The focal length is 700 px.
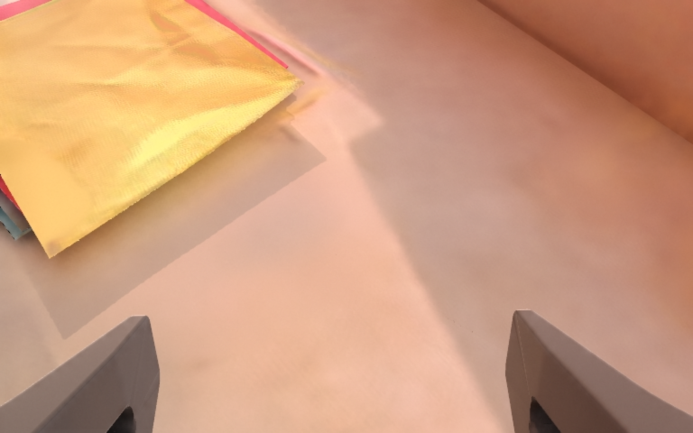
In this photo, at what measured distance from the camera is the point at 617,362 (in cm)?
29.0

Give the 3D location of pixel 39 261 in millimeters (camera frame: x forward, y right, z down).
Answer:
(286, -126, 18)

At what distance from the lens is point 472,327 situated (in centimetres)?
29.2

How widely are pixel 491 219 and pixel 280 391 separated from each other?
138mm

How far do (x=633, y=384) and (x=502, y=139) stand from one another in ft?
1.012

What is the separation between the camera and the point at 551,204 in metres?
0.351

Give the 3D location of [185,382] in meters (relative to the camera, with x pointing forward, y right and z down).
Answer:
(0.258, -0.060, 0.062)

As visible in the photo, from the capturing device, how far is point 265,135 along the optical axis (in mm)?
357

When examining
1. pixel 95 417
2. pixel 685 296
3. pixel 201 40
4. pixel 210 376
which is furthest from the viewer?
pixel 201 40

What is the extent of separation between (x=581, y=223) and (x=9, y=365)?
0.260 metres

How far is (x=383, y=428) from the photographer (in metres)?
0.256

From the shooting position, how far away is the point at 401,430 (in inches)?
10.09

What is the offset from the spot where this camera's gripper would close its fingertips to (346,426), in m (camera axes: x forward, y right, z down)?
(0.138, 0.002, 0.056)

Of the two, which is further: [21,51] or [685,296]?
[21,51]

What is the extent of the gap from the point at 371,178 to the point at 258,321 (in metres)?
0.102

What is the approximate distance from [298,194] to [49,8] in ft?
0.591

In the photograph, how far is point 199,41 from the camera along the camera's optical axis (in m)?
0.381

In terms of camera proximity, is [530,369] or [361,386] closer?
[530,369]

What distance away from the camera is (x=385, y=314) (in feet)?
0.955

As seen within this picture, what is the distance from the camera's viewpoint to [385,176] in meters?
0.348

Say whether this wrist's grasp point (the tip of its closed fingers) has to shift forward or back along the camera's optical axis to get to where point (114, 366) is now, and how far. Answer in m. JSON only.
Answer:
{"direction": "back", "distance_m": 0.022}

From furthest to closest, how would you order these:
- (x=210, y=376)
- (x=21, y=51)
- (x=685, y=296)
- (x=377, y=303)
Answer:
(x=21, y=51) > (x=685, y=296) > (x=377, y=303) > (x=210, y=376)

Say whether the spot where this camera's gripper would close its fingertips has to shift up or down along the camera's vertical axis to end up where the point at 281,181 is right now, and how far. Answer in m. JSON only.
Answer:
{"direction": "up", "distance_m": 0.038}

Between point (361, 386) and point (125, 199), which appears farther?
point (125, 199)

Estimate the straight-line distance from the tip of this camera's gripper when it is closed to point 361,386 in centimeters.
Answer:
15.6

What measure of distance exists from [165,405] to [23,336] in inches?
2.44

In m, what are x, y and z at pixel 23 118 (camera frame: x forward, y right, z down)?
(0.320, -0.148, -0.045)
